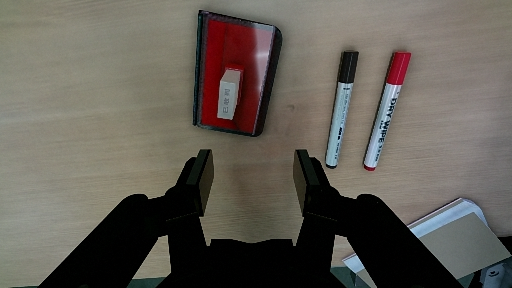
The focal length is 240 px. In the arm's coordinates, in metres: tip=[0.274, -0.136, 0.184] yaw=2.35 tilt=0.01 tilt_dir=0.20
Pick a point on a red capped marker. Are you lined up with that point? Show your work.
Red capped marker: pixel (384, 111)
Where the gripper would land: (255, 94)
Gap right in the picture ≈ 0.149 m
Gap up in the picture ≈ -0.018 m
Picture right, in the arm's axes = (cos(yaw), sin(yaw)) = (cos(2.35), sin(2.35)) = (-0.703, 0.711)
Picture up, in the arm's axes = (-sin(yaw), cos(yaw)) = (-0.711, -0.703)
Move = gap right × picture right + gap up × picture up = 0.149 × (-0.703, 0.711) + (-0.018) × (-0.711, -0.703) = (-0.092, 0.119) m
Goal = tip + move = (0.274, -0.136) + (-0.092, 0.119) = (0.182, -0.017) m
Distance to move = √((-0.092)² + 0.119²) = 0.150 m
Lined up (within 0.02 m)? 0.150 ≥ 0.02, so no
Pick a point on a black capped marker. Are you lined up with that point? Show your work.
Black capped marker: pixel (340, 107)
Where the gripper would land: (255, 94)
Gap right in the picture ≈ 0.098 m
Gap up in the picture ≈ -0.012 m
Picture right, in the arm's axes = (cos(yaw), sin(yaw)) = (cos(2.35), sin(2.35)) = (-0.703, 0.711)
Picture up, in the arm's axes = (-sin(yaw), cos(yaw)) = (-0.711, -0.703)
Move = gap right × picture right + gap up × picture up = 0.098 × (-0.703, 0.711) + (-0.012) × (-0.711, -0.703) = (-0.060, 0.078) m
Goal = tip + move = (0.274, -0.136) + (-0.060, 0.078) = (0.214, -0.058) m
Distance to move = √((-0.060)² + 0.078²) = 0.098 m
Lined up (within 0.02 m)? 0.098 ≥ 0.02, so no
